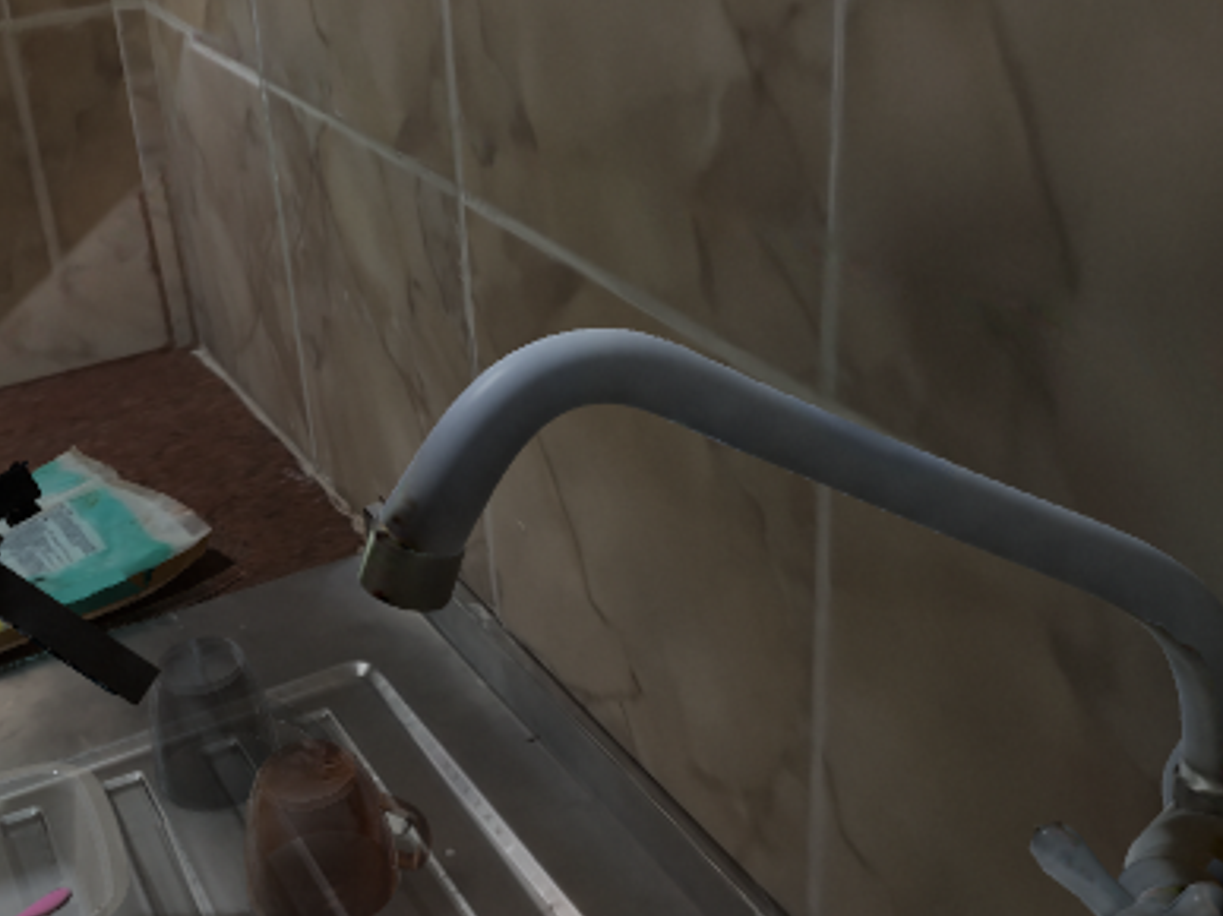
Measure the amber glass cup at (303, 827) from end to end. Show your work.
True size ≈ 10.1 cm
Edge pixels: (256, 780), (381, 906)
Size in pixels = √((381 - 256)² + (906 - 780)²) = 177 px
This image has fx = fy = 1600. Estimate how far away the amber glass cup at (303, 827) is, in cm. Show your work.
Distance = focal length · true size / size in pixels = 1600 · 10.1 / 177 = 91.3 cm
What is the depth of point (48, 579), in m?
1.148
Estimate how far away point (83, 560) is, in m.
1.167
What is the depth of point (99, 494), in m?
1.248
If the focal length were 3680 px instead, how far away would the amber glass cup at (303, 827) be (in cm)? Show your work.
Distance = focal length · true size / size in pixels = 3680 · 10.1 / 177 = 210.0 cm
